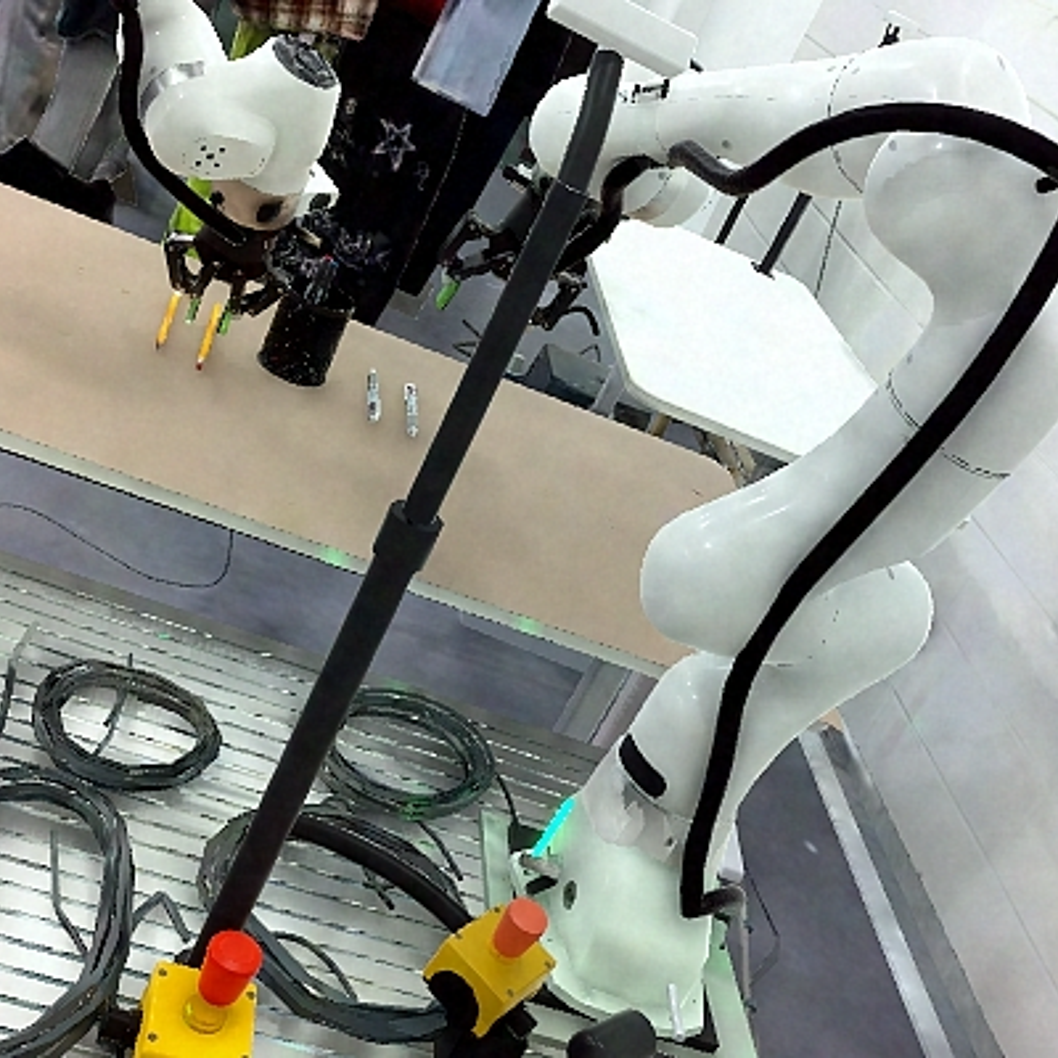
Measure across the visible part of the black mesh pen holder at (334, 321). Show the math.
True span ≈ 7.8 cm
Edge pixels: (272, 318), (338, 345)
Apparent span = √((338 − 272)² + (345 − 318)²) = 71 px
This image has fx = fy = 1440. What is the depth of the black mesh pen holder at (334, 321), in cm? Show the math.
Depth = focal length × true span ÷ apparent span = 1440 × 7.8 ÷ 71 = 158.2 cm
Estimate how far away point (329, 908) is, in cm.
115.1
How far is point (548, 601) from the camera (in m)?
1.432
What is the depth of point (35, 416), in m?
1.323
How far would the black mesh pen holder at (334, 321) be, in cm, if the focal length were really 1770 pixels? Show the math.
Depth = focal length × true span ÷ apparent span = 1770 × 7.8 ÷ 71 = 194.5 cm
